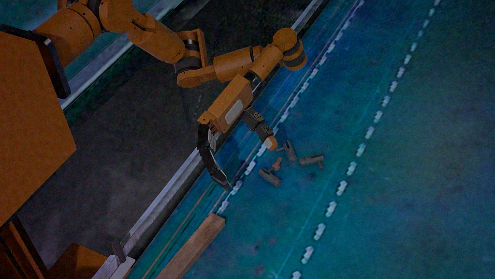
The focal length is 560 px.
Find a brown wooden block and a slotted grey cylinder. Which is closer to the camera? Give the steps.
Brown wooden block: at (188, 249), depth ≈ 133.1 cm
Slotted grey cylinder: at (305, 161), depth ≈ 152.0 cm
Compare the depths: 133.1 < 152.0
Answer: brown wooden block
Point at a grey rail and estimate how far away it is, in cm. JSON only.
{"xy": [149, 216], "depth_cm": 143.4}
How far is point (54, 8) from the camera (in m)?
2.203
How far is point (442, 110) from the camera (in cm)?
165.6
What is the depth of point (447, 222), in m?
1.372
